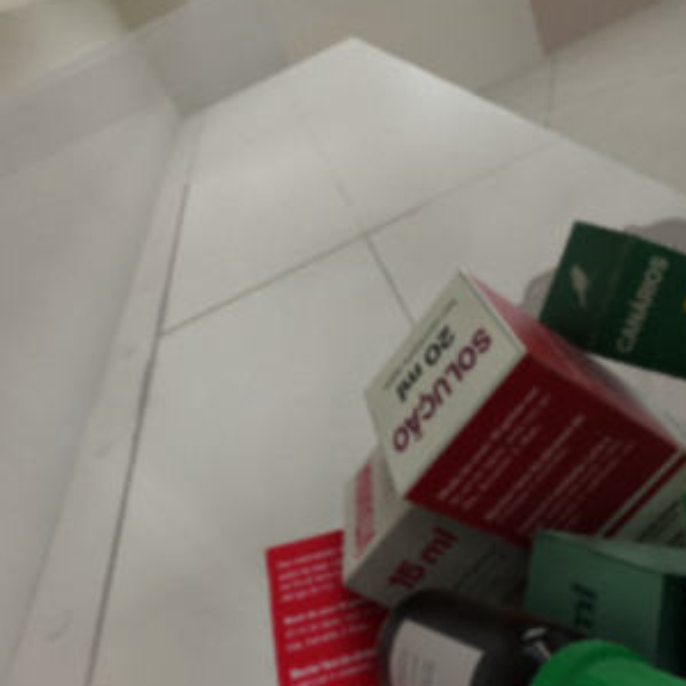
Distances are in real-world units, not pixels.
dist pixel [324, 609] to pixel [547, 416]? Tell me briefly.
roughly 74mm
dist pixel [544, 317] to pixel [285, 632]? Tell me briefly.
roughly 97mm
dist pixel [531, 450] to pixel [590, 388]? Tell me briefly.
roughly 17mm
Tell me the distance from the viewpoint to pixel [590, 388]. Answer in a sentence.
It's roughly 118mm from the lens.
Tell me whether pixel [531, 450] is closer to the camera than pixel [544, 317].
Yes
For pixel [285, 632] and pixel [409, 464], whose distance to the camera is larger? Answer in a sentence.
It's pixel [285, 632].
